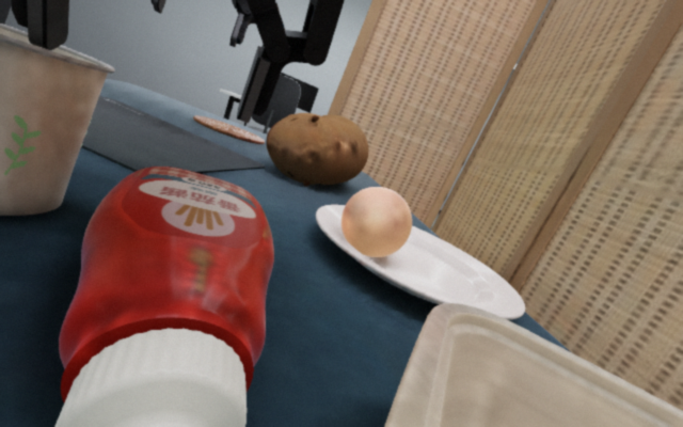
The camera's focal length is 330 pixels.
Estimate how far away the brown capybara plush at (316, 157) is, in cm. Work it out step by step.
True span ≈ 9.9 cm
Endpoints: (316, 114), (316, 183)
Span in the image = 183 - 114 = 69 px
Depth = focal length * true span / span in the image = 330 * 9.9 / 69 = 47.3 cm
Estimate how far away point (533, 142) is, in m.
0.81
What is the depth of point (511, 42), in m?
1.03
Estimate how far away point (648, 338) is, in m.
0.46
